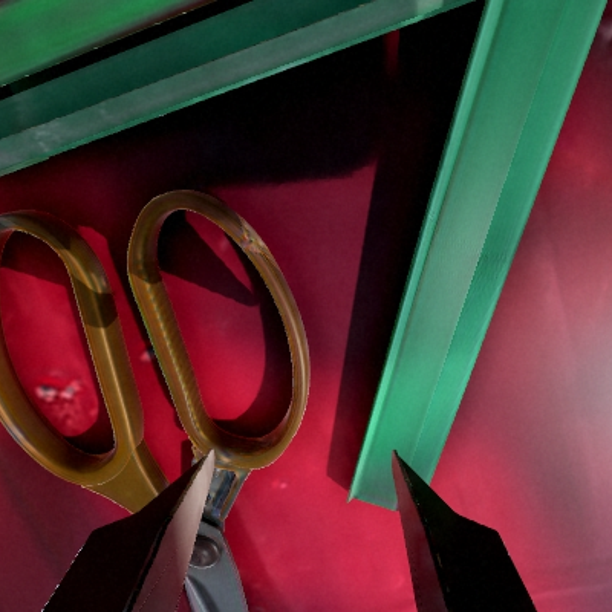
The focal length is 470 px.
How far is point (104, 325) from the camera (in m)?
0.140
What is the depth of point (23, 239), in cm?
14.6
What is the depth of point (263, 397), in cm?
15.8
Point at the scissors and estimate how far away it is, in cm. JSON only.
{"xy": [135, 478], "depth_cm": 15.6}
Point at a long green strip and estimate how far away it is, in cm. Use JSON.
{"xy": [487, 167], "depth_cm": 12.5}
